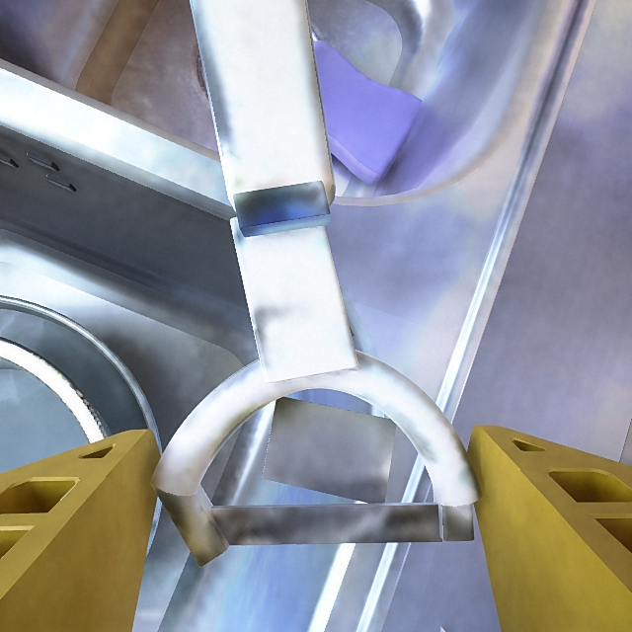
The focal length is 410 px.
What's the straight distance from pixel (280, 455) over to the silver metal bowl at (12, 358)? Reply in plain English. Estimated: 18.4 cm.
Distance of pixel (77, 158) from the lens? Reply in plain English. Around 15.1 cm.
What's the depth of pixel (386, 430) in this frame? Reply in plain English. Close to 9.7 cm.
the silver metal bowl at (12, 358) or the white vegetable peeler at (328, 456) nearer to camera
Reply in plain English. Should be the white vegetable peeler.
Pick the farther one: pixel (280, 455) or pixel (393, 175). Reply in plain English. Pixel (393, 175), it's more distant.
depth of pixel (7, 445)
Reply in plain English. Close to 25.2 cm.
What's the camera depth reading for pixel (417, 101)? Reply in plain English. It's about 31.9 cm away.
